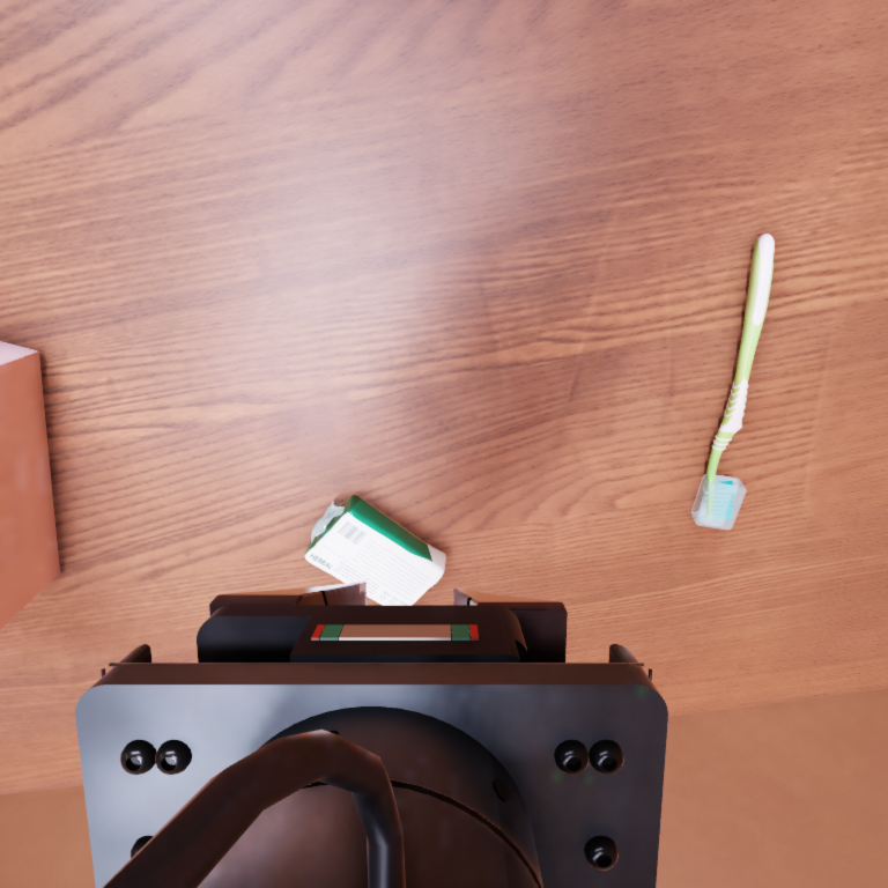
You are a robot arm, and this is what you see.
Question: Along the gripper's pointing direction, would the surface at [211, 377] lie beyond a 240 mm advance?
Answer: no

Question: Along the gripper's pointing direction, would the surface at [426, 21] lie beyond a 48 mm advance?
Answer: yes

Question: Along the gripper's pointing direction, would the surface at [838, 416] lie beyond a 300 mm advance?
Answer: no

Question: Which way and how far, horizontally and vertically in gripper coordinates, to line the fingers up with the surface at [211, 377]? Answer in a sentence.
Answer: The sideways and vertical offset from the gripper's axis to the surface at [211, 377] is 135 mm to the left and 84 mm up.

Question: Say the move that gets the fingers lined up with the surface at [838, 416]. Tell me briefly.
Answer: Approximately 274 mm to the right and 58 mm up.

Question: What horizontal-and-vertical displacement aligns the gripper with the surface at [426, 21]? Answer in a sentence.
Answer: The offset is 4 mm to the right and 250 mm up.

